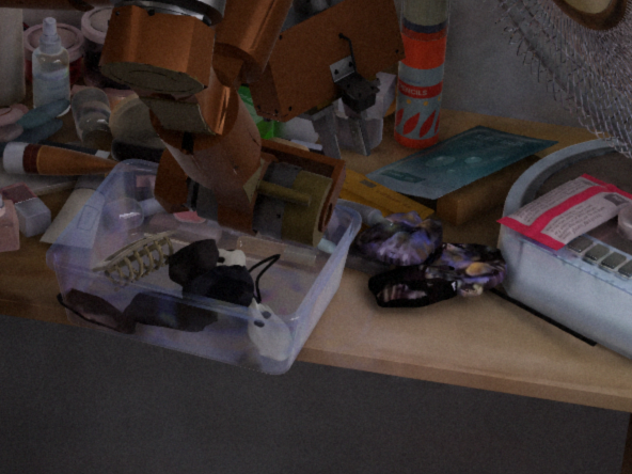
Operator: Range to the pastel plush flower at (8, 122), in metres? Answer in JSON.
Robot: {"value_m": 2.40}
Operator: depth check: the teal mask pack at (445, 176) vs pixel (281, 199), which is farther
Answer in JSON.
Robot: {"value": "teal mask pack at (445, 176)"}
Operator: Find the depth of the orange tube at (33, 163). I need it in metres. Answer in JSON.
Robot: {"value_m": 2.36}
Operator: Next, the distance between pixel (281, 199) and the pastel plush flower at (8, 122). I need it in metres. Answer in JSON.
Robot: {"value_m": 0.56}
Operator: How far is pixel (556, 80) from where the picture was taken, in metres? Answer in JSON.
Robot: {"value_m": 2.27}
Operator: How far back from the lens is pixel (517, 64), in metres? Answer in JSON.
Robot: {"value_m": 2.49}
